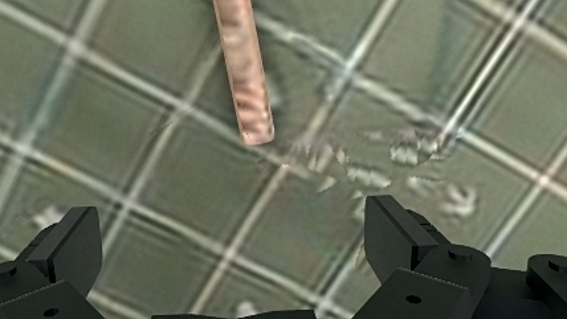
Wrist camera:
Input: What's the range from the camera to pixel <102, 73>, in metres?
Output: Depth: 0.175 m.
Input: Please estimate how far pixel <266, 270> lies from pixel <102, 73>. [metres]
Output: Estimated: 0.111 m.
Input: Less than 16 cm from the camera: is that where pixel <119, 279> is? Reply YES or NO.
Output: NO
